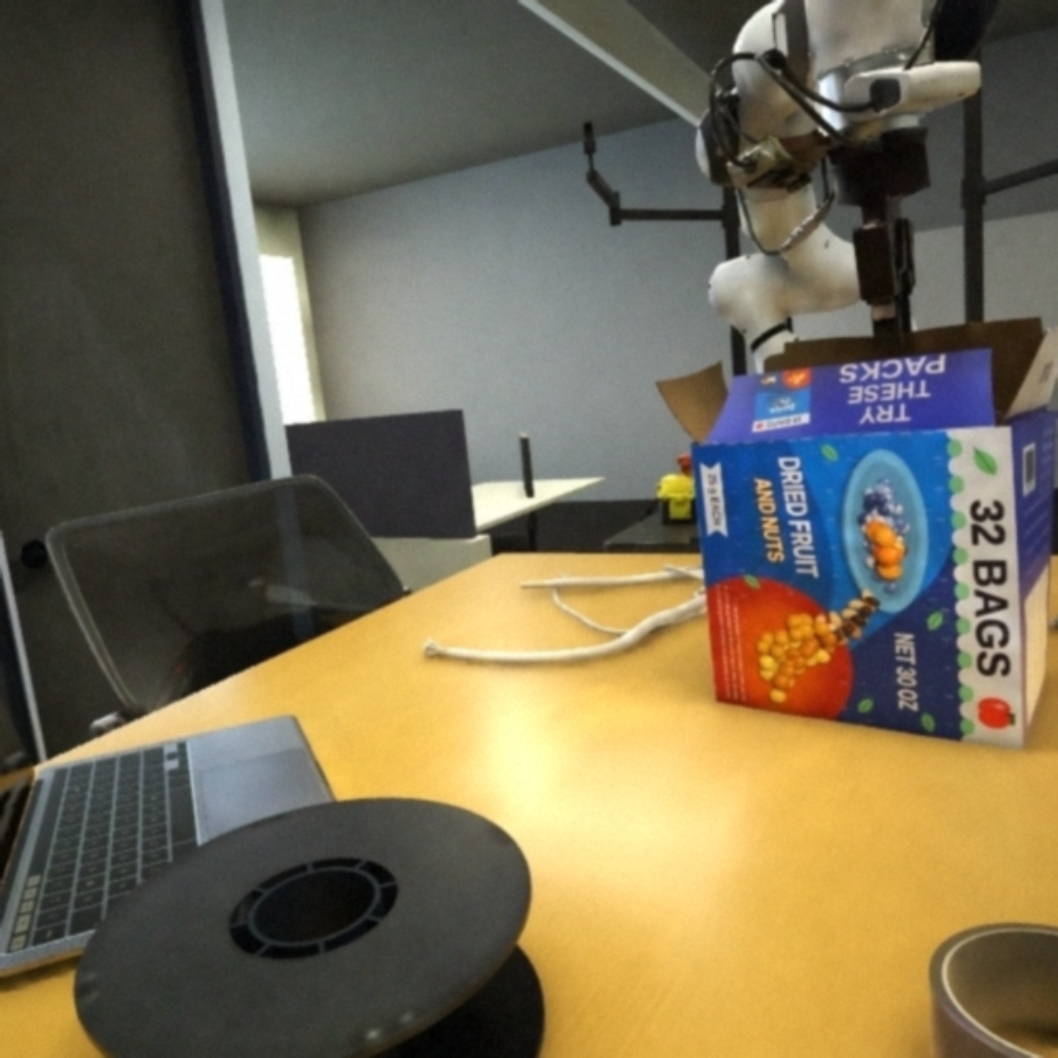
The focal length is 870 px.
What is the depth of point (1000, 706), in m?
0.621
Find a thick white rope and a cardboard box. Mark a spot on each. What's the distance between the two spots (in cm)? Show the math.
Thick white rope: pixel (657, 619), depth ≈ 96.7 cm
Cardboard box: pixel (857, 475), depth ≈ 64.9 cm
Offset across the image ≈ 17.4 cm
Depth offset = 96.7 - 64.9 = 31.8 cm
Distance = √(offset across the image² + depth offset²) = √(17.4² + 31.8²) = 36.2 cm
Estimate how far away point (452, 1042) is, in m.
0.391
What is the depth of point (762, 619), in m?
0.713
